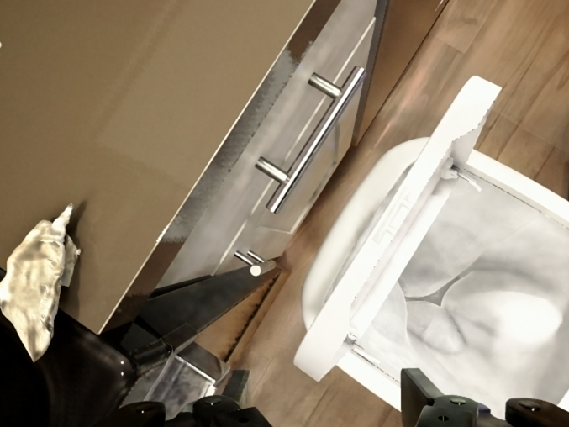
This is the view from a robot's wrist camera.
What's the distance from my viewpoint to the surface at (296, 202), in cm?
75.7 cm
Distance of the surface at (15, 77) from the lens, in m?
0.231 m
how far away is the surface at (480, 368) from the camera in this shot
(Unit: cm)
74.5 cm
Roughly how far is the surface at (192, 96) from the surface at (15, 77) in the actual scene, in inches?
3.6 in
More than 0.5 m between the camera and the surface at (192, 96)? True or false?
false
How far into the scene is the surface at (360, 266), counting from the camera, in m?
0.295 m
